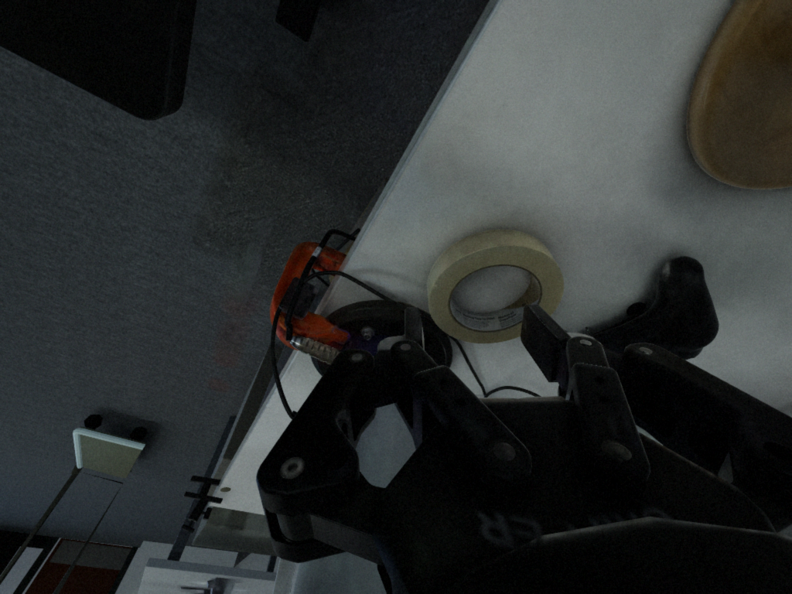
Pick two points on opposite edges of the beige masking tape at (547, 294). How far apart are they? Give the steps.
Real size ≈ 11.6 cm
Edges: (435, 324), (548, 249)
Size in pixels = √((548 - 435)² + (324 - 249)²) = 136 px
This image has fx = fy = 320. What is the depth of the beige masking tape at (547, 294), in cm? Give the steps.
Depth = focal length · real size / size in pixels = 320 · 11.6 / 136 = 27.3 cm
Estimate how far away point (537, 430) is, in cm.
8.5
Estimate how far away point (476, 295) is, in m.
0.311
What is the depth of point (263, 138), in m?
0.908
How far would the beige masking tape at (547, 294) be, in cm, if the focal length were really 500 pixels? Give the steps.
Depth = focal length · real size / size in pixels = 500 · 11.6 / 136 = 42.6 cm
